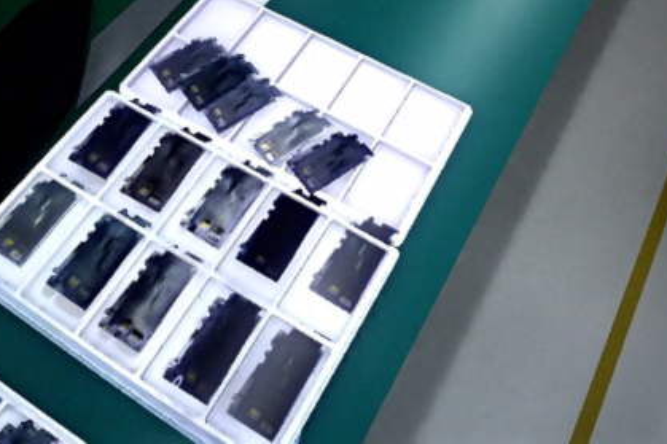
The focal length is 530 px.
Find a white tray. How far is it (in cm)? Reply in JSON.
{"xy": [315, 70], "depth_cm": 71.9}
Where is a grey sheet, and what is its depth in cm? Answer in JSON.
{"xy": [136, 18], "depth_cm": 76.8}
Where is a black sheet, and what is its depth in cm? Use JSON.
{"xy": [39, 89], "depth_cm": 70.6}
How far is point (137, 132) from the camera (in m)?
0.653
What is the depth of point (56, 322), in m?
0.547
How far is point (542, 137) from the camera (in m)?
1.606
